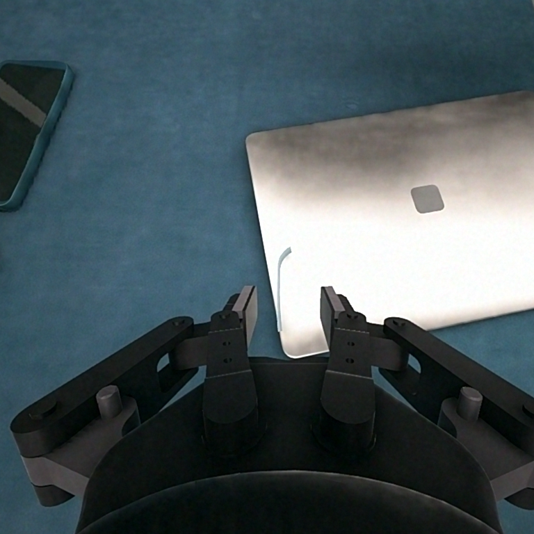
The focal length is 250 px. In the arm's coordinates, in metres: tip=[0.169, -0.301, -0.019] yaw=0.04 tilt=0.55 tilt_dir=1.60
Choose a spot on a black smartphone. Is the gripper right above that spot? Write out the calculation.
Black smartphone: at (19, 144)
Where the gripper would land: (287, 312)
Offset right in the image ≈ -0.263 m
Offset up in the image ≈ 0.162 m
Image right, in the arm's axes = (cos(yaw), sin(yaw)) = (cos(0.04), sin(0.04)) = (0.999, 0.040)
Image up, in the arm's axes = (-sin(yaw), cos(yaw)) = (-0.040, 0.999)
Move = offset right * image right + offset up * image up = -0.263 * (0.999, 0.040) + 0.162 * (-0.040, 0.999) = (-0.269, 0.151) m
Target = tip + move = (0.169, -0.301) + (-0.269, 0.151) = (-0.100, -0.150) m
Length of the move = sqrt((-0.269)^2 + 0.151^2) = 0.308 m
Lined up (within 0.02 m)? 0.308 >= 0.02, so no
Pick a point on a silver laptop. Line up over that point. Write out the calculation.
Silver laptop: at (374, 226)
Where the gripper would land: (287, 312)
Offset right in the image ≈ 0.076 m
Offset up in the image ≈ 0.074 m
Image right, in the arm's axes = (cos(yaw), sin(yaw)) = (cos(0.04), sin(0.04)) = (0.999, 0.040)
Image up, in the arm's axes = (-sin(yaw), cos(yaw)) = (-0.040, 0.999)
Move = offset right * image right + offset up * image up = 0.076 * (0.999, 0.040) + 0.074 * (-0.040, 0.999) = (0.073, 0.077) m
Target = tip + move = (0.169, -0.301) + (0.073, 0.077) = (0.242, -0.224) m
Length of the move = sqrt(0.073^2 + 0.077^2) = 0.106 m
Already lined up (within 0.02 m)? 0.106 >= 0.02, so no
